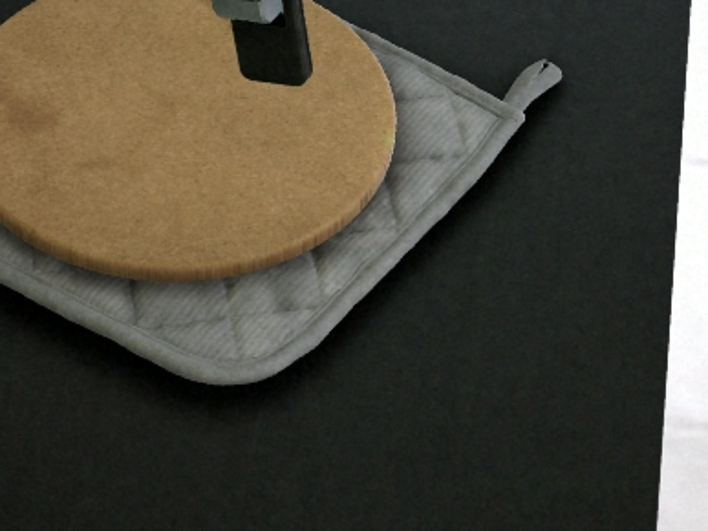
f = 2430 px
(1) 200 cm — is the round wooden board near (176, 132) closer than that to the camera?
Solution: Yes.
(2) Measured from the camera, is the spot at (10, 22) farther than the spot at (306, 54)?
Solution: Yes.
(3) Does the spot at (677, 11) sit beyond the 73 cm mark from the camera?
Solution: Yes.
(4) Any idea how far the spot at (249, 271) is from the round wooden board near (176, 132)? Reply in plain English.
Solution: About 7.8 cm apart.
(5) Say whether the grey pot holder near (436, 121) is located less than 130 cm from the camera that shot this.
Solution: Yes.
(6) Where along the depth axis is the spot at (35, 295), counting from the camera? Reply in plain English.
Solution: It's 94.9 cm away.
(7) How far are the grey pot holder near (436, 121) and the spot at (677, 11) from each other? Reply in plain English.
Solution: roughly 14.3 cm
(8) Distance of the spot at (628, 33) from camera < 200 cm?
Solution: Yes.
